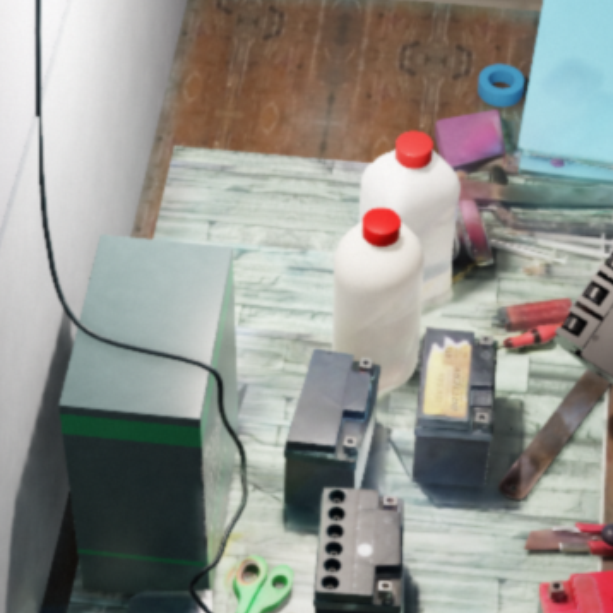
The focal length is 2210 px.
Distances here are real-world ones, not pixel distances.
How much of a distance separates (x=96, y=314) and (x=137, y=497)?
0.508 feet

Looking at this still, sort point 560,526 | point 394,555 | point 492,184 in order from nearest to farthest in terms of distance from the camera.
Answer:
1. point 394,555
2. point 560,526
3. point 492,184

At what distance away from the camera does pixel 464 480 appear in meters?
2.002

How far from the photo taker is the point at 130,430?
1.755m

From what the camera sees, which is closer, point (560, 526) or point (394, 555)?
point (394, 555)

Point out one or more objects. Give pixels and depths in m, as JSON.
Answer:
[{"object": "white plastic bottles", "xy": [380, 278], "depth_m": 1.958}]

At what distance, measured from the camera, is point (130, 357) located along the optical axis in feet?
5.832

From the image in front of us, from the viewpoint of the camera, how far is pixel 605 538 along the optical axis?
1.947 m

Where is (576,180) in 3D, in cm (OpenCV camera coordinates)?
(27.7, -12.9, 227.2)

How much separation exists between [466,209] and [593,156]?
0.150m

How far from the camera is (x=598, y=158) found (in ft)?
7.431

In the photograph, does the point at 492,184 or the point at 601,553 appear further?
the point at 492,184

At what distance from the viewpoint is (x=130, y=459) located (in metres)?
1.783

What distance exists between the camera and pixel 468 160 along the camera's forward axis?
2263mm

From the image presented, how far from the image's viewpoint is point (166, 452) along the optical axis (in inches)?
69.69

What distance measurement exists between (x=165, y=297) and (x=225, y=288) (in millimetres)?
50

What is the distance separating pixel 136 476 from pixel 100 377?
93mm

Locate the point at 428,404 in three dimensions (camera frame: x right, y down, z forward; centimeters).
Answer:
(10.8, 8.7, 195.3)
